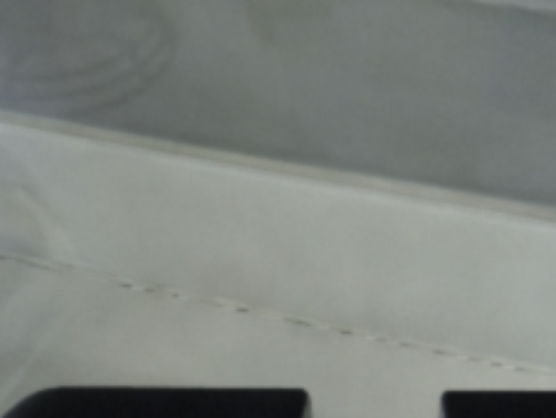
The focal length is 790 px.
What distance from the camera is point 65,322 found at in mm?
463

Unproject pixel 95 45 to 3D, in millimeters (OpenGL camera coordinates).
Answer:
(-80, 73, -371)

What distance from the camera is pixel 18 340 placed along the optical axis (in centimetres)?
45.8

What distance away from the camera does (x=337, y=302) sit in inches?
16.91

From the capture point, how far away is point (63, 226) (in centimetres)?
46.7

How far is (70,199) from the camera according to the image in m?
0.446

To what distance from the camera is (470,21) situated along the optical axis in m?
0.292

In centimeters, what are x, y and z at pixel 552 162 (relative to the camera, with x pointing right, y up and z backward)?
(11.6, 2.0, -32.3)

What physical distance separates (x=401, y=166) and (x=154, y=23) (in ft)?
0.405

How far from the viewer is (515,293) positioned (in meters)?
0.374

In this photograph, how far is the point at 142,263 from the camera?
467 millimetres

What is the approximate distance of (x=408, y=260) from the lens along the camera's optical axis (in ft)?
1.263

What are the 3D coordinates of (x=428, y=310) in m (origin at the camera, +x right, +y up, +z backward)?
(0.079, -0.053, -0.407)
